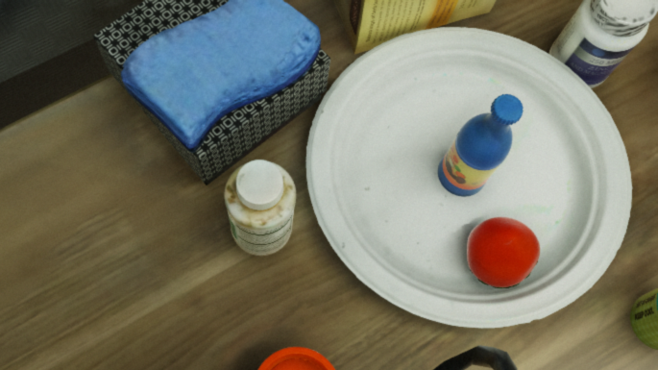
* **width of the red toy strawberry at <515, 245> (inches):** 2
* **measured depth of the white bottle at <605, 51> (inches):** 19
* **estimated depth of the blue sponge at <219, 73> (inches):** 18
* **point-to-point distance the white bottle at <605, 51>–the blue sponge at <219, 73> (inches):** 10
